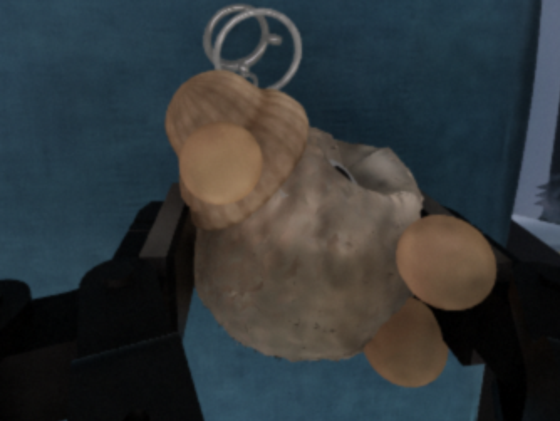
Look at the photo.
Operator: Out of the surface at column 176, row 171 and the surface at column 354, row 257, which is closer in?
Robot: The surface at column 354, row 257.
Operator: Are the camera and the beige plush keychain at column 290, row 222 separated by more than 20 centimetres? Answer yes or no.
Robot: No.
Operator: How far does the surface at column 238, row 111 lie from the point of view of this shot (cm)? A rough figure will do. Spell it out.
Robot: Eight centimetres.
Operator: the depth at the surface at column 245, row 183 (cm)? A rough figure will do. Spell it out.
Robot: Eight centimetres.
